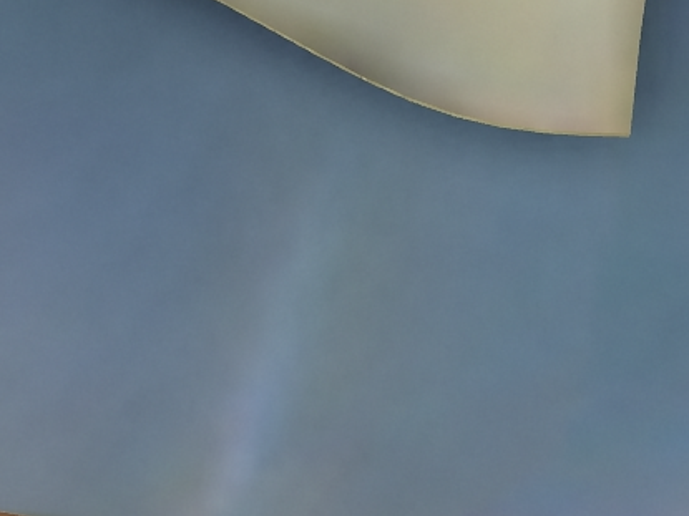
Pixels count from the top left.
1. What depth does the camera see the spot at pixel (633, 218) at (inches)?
7.9
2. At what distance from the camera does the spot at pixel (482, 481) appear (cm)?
19.6
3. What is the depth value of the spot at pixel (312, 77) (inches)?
7.8
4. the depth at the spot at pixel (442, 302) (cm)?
19.8
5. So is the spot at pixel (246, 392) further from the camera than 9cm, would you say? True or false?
True
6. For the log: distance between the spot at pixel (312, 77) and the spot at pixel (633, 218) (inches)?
2.2
